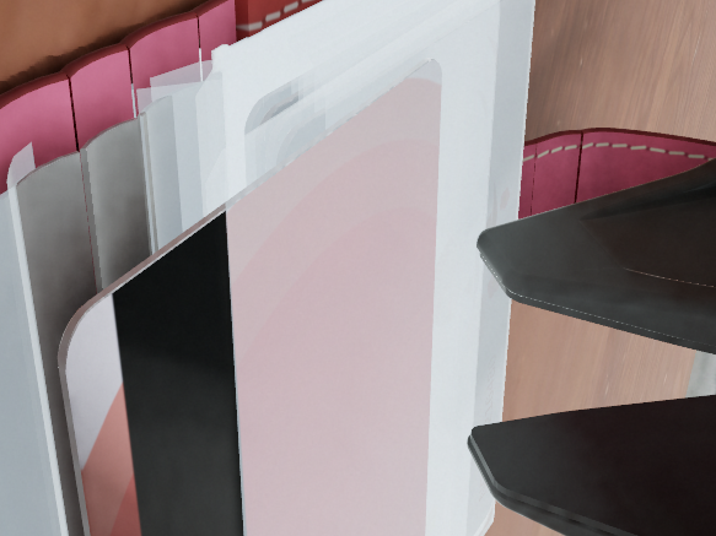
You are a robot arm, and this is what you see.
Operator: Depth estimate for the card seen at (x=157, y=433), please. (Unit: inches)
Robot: Roughly 3.1 in
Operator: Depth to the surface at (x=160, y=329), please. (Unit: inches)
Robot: Roughly 3.0 in
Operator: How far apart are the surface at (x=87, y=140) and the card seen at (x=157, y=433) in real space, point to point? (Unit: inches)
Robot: Roughly 0.9 in
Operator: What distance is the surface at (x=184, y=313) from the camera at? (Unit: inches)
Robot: Roughly 3.0 in
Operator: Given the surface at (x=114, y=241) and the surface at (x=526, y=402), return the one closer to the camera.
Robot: The surface at (x=114, y=241)
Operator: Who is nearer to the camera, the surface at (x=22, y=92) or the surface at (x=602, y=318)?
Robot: The surface at (x=22, y=92)
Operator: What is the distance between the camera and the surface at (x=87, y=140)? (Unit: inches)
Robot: Roughly 3.2 in
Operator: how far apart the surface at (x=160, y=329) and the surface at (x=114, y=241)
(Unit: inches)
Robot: Roughly 0.6 in
